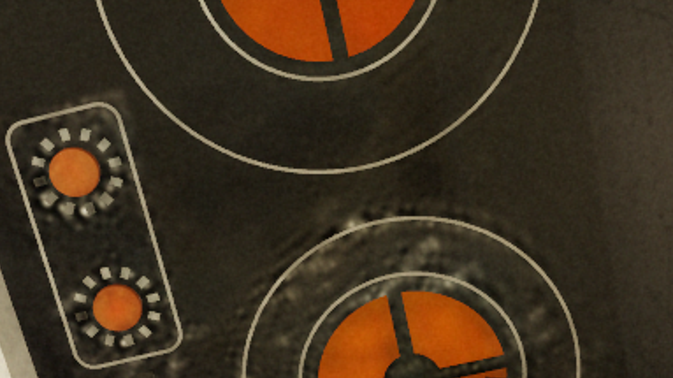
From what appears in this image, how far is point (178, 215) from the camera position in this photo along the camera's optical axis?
245mm

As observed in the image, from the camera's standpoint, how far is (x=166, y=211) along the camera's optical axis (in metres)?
0.24

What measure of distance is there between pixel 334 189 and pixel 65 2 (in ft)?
0.26

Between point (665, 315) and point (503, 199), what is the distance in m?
0.06

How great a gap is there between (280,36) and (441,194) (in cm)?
5.7

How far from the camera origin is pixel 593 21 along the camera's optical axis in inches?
9.26

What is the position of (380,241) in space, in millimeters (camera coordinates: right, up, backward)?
(11, -14, -248)

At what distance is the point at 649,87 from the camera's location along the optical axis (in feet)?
0.79

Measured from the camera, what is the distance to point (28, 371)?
25.4cm

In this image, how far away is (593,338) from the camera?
257 millimetres

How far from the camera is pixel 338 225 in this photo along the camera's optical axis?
9.71 inches

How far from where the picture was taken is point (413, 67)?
9.32 inches

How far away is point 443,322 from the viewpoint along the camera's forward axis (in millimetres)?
254

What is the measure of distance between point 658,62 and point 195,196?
0.12 meters

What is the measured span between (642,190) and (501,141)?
0.128ft

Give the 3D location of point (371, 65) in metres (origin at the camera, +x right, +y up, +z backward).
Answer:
(0.009, 0.030, -0.236)

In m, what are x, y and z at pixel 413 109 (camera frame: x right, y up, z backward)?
(0.019, 0.020, -0.240)

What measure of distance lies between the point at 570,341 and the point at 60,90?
0.15 m
